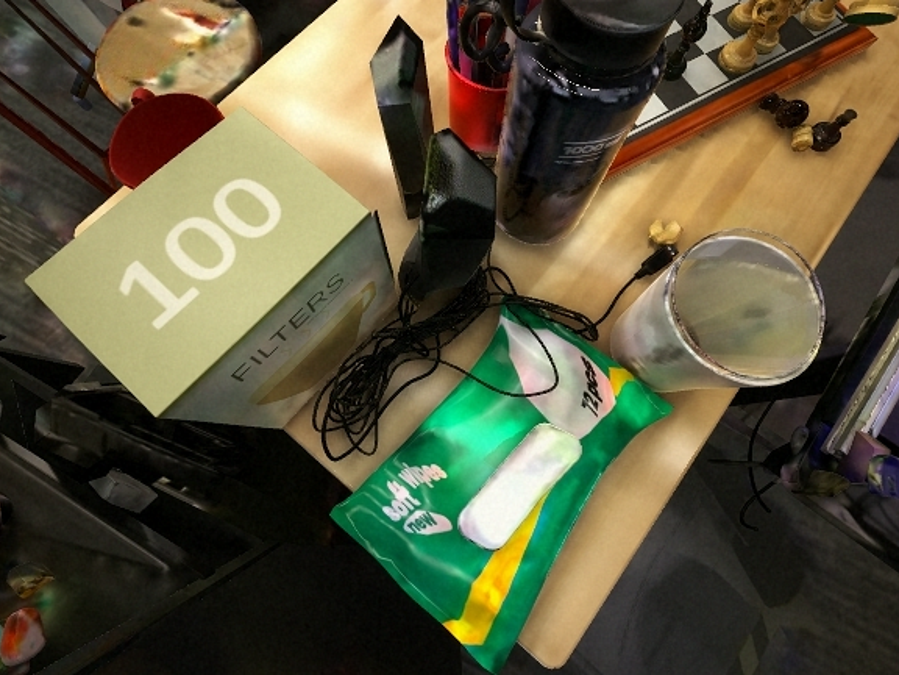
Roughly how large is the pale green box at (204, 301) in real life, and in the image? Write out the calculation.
Real size ≈ 15.6 cm
Endpoints: (122, 384), (329, 177)
Size in pixels = √((329 − 122)² + (384 − 177)²) = 293 px
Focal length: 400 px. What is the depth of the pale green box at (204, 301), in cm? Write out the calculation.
Distance = focal length × real size ÷ size in pixels = 400 × 15.6 ÷ 293 = 21.3 cm
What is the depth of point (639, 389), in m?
0.342
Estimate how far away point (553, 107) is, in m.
0.239
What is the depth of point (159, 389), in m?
0.204
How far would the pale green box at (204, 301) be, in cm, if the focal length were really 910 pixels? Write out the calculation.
Distance = focal length × real size ÷ size in pixels = 910 × 15.6 ÷ 293 = 48.5 cm
